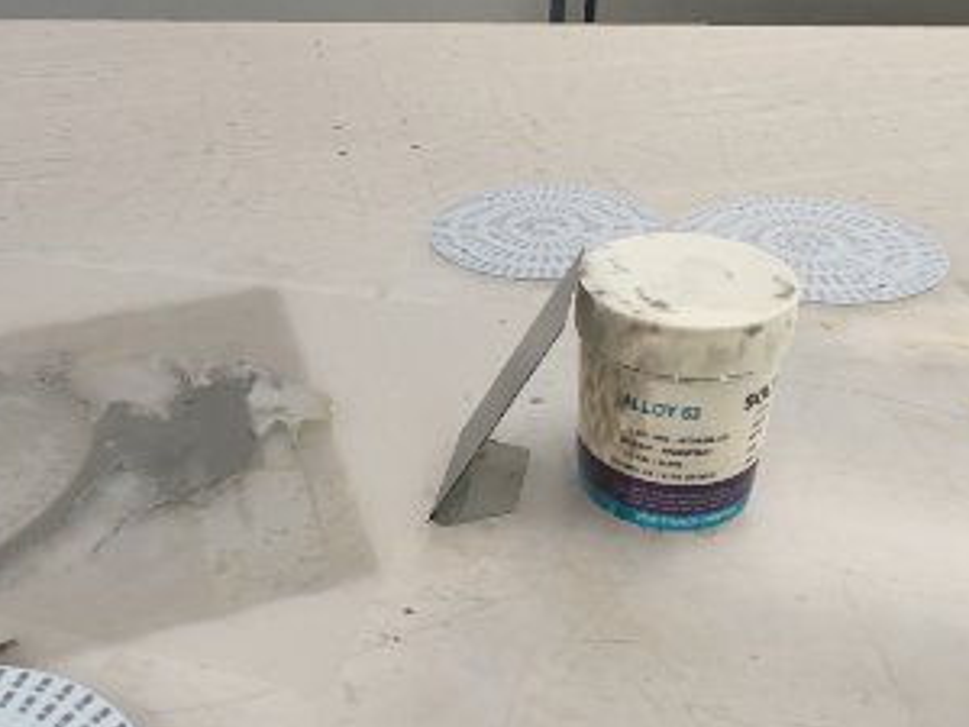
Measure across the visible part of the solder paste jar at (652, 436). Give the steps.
Real span ≈ 5.4 cm
Edge pixels: (578, 428), (762, 448)
Span in pixels = √((762 − 578)² + (448 − 428)²) = 185 px
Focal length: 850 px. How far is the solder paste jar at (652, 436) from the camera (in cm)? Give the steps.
Distance from the camera = focal length × real span ÷ span in pixels = 850 × 5.4 ÷ 185 = 24.8 cm
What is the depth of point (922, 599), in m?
0.23
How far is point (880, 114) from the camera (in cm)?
61.3
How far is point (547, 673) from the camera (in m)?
0.22
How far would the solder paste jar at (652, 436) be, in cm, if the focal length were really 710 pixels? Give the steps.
Distance from the camera = focal length × real span ÷ span in pixels = 710 × 5.4 ÷ 185 = 20.7 cm
